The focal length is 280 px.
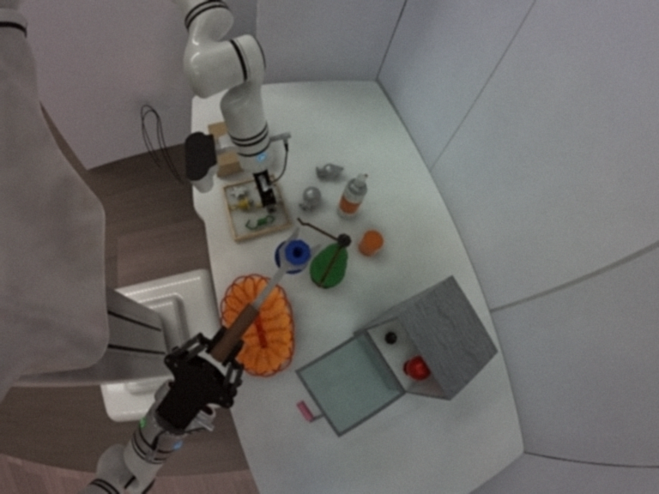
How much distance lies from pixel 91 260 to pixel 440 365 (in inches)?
16.20

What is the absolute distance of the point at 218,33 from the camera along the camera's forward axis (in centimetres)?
25.7

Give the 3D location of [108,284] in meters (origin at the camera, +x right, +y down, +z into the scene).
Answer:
(-1.094, 0.185, 1.105)

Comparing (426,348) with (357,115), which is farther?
(357,115)

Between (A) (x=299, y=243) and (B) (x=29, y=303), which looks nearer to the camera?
(B) (x=29, y=303)

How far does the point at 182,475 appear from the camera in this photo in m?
0.85

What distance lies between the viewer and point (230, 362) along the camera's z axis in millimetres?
267

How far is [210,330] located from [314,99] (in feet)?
2.63

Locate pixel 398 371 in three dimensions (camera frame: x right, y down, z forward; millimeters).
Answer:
(113, 204, 425)

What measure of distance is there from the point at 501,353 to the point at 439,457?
27.9cm

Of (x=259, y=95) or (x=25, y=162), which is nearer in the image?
(x=25, y=162)

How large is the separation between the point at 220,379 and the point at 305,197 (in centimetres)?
40.2

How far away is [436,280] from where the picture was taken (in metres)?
0.60

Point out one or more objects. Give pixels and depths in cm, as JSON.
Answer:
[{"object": "orange basket", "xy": [277, 350], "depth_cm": 47.8}, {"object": "grey box", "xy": [450, 321], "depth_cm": 33.6}, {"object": "orange lid", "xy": [374, 239], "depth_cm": 56.1}, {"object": "tree", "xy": [335, 264], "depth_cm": 43.6}, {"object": "container", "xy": [351, 207], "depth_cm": 56.4}]

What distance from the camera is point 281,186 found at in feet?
2.02

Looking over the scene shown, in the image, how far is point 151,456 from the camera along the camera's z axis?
8.33 inches

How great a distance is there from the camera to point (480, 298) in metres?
0.60

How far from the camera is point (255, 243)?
55.6 centimetres
